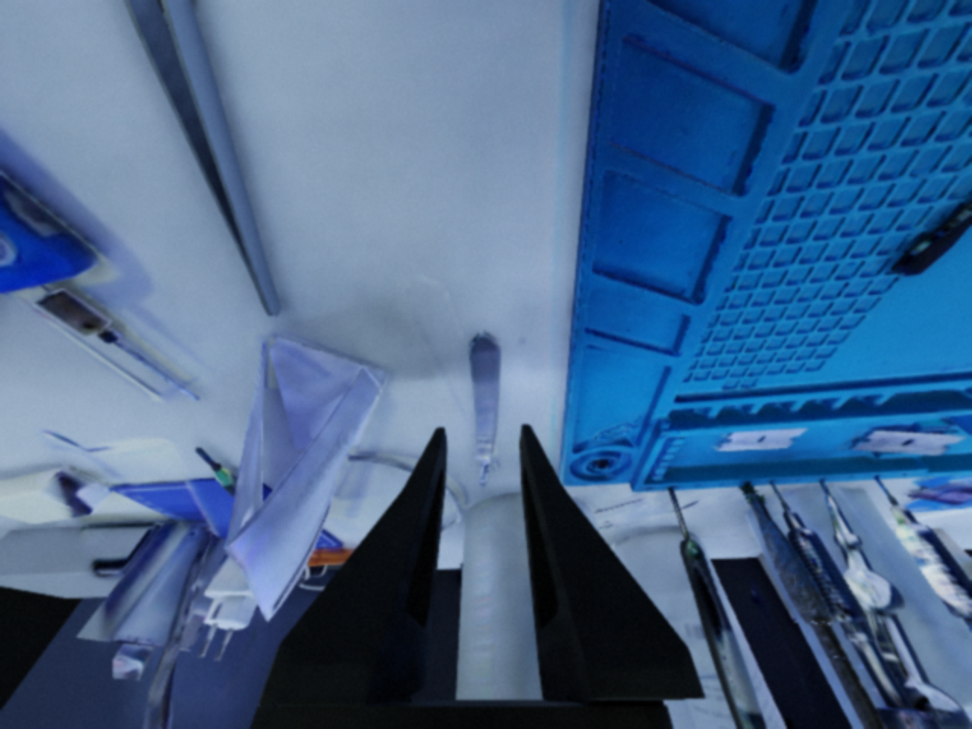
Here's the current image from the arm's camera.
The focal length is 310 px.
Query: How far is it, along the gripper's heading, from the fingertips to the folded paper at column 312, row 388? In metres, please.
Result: 0.025 m
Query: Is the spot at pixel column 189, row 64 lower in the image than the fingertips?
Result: no
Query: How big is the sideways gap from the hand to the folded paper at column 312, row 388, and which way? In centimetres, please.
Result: left: 8.0 cm
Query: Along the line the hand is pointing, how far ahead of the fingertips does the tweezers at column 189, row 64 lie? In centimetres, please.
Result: 2.0 cm
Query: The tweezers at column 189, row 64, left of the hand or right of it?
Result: left
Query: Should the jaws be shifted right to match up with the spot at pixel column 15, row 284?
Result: no
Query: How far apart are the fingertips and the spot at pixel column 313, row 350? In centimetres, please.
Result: 7.8 cm
